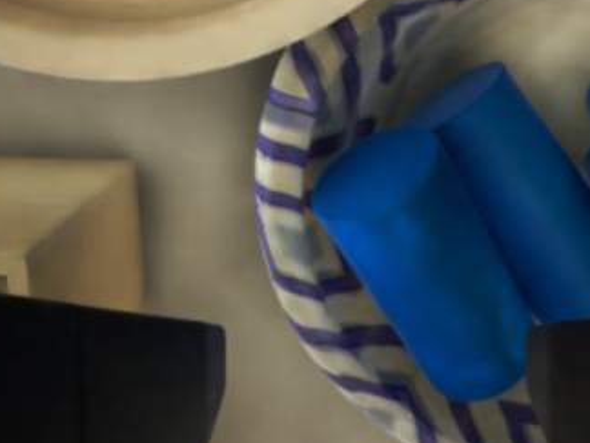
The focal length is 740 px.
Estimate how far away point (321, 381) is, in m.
0.21
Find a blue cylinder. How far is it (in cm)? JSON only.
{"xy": [401, 206], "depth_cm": 13.9}
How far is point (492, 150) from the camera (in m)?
0.16
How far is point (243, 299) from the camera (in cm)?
20.9
